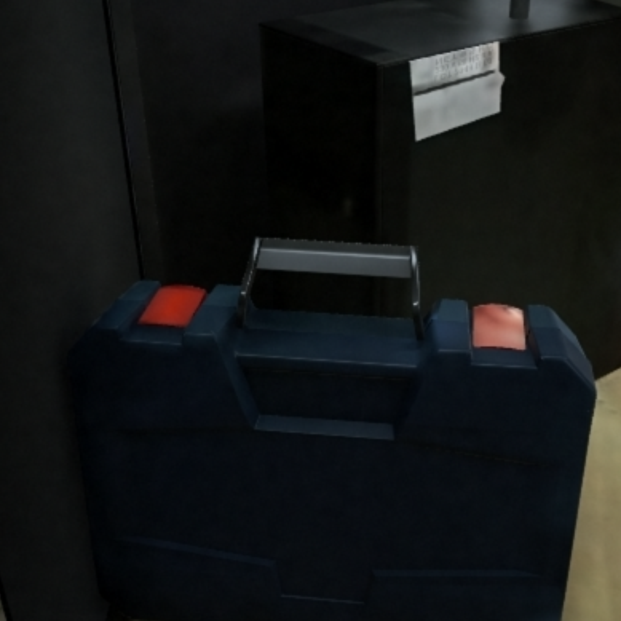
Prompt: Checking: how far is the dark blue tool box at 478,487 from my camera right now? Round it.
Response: Approximately 67 cm.

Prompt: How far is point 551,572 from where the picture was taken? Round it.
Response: Estimated at 69 cm.

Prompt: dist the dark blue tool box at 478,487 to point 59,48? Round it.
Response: Somewhere around 44 cm.

